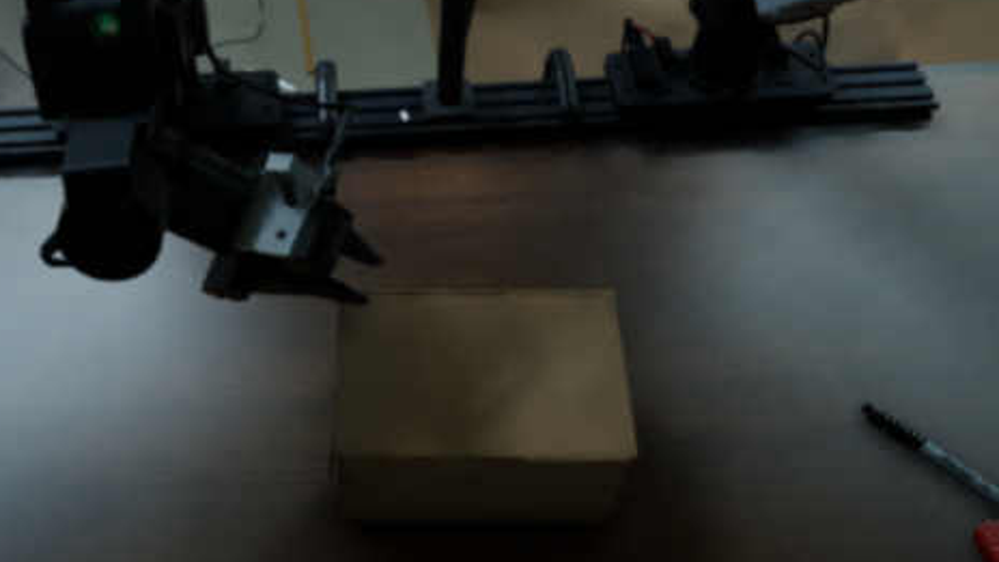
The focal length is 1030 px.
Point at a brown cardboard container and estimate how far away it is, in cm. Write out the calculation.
Location: (442, 386)
Endpoints: (334, 405), (630, 405)
Size in pixels = 630 - 334 = 296 px
Real size ~ 19.5 cm
Depth = focal length * real size / size in pixels = 1030 * 19.5 / 296 = 67.9 cm
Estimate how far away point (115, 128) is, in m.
0.569
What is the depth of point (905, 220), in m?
0.891
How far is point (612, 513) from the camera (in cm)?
74.6
